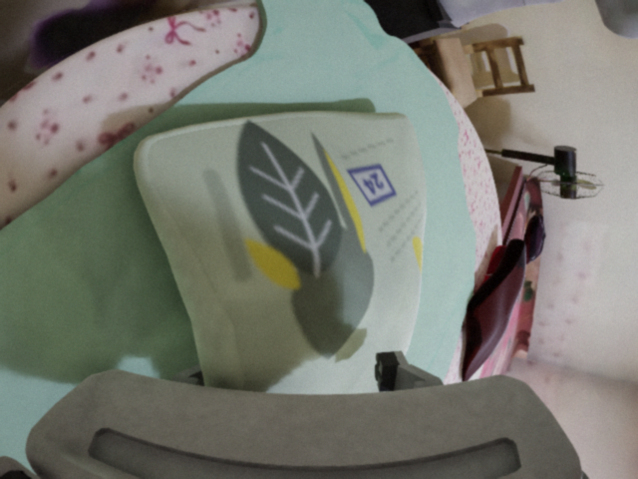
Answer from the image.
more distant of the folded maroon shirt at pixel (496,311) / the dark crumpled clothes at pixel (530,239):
The dark crumpled clothes.
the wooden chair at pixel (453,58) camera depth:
1.096 meters.
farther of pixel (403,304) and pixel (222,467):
Pixel (403,304).
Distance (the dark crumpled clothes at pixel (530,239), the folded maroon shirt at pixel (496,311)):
1.246 meters.
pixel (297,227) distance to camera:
0.123 meters.
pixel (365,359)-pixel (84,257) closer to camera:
Pixel (84,257).
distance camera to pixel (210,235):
0.105 meters.
